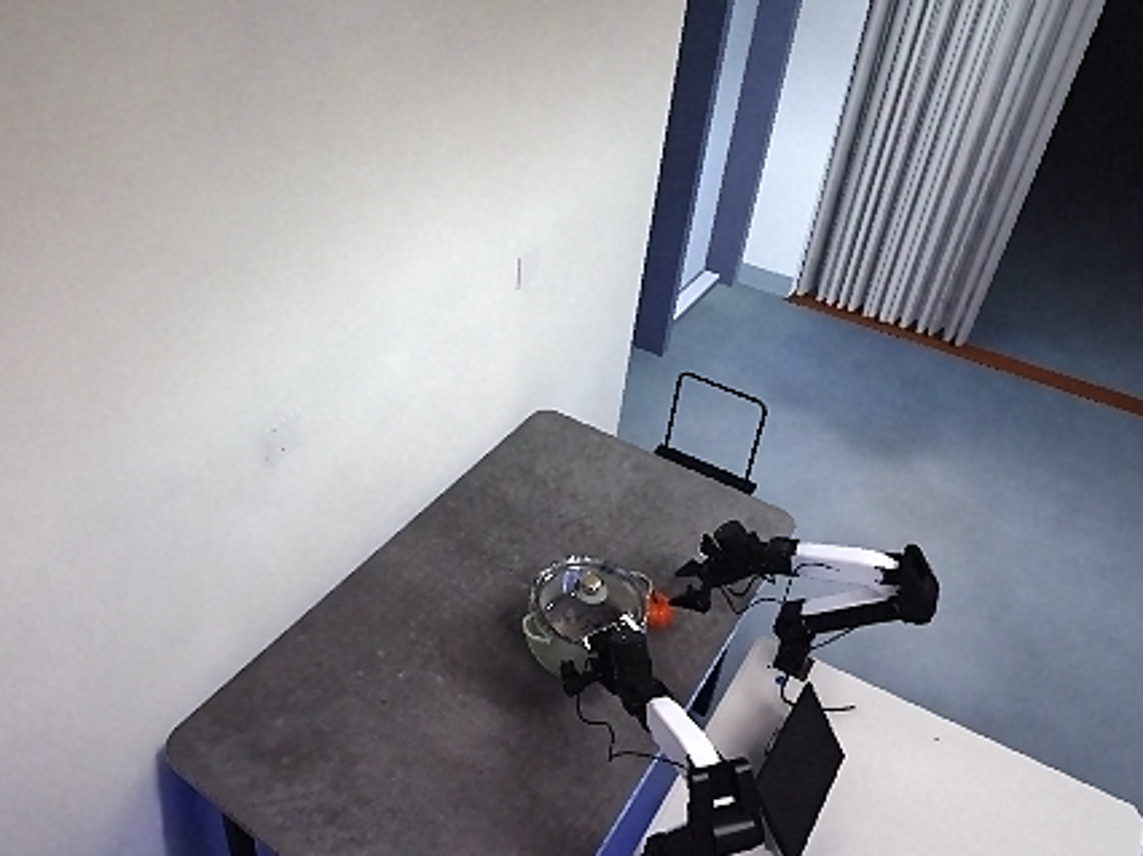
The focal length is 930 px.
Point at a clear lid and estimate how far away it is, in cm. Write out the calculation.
Position in the image: (572, 599)
Opposite edges: (534, 608), (640, 585)
Apparent size = √((640 - 534)² + (608 - 585)²) = 108 px
True size ≈ 23.2 cm
Distance from the camera = focal length · true size / apparent size = 930 · 23.2 / 108 = 199.8 cm
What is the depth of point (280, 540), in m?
1.849
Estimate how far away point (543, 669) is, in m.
1.922
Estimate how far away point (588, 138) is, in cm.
231.5
